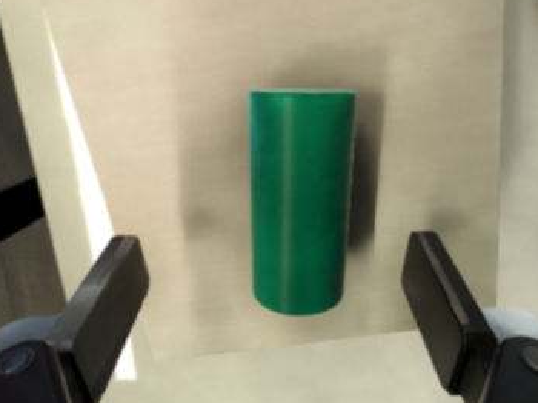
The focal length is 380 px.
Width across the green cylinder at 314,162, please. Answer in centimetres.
The estimated width of the green cylinder at 314,162 is 2.7 centimetres.
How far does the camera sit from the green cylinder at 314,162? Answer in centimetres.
The distance from the camera to the green cylinder at 314,162 is 9.3 centimetres.
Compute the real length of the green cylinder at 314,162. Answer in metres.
The longest side of the green cylinder at 314,162 is approximately 0.061 metres.
